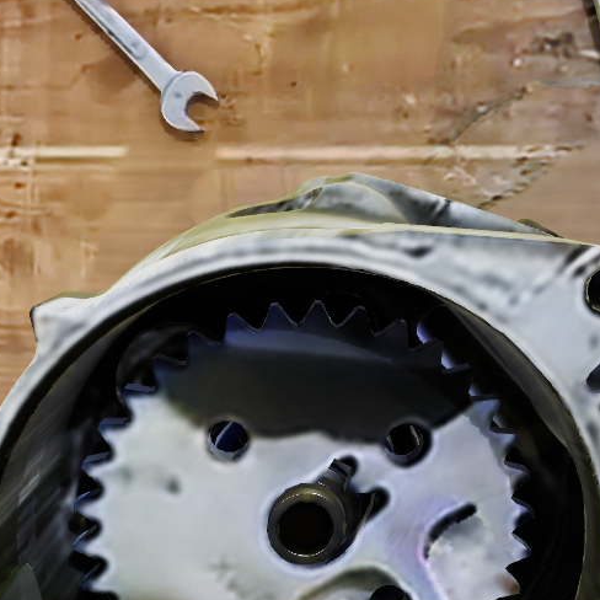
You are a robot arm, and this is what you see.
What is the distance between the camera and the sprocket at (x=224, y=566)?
11.3 cm.

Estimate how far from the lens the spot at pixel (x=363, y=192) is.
12.6 cm.

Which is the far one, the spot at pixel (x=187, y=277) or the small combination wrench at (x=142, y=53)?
The small combination wrench at (x=142, y=53).

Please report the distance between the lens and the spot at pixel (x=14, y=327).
26.1 cm.

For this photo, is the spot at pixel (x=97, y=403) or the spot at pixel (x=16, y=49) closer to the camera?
The spot at pixel (x=97, y=403).

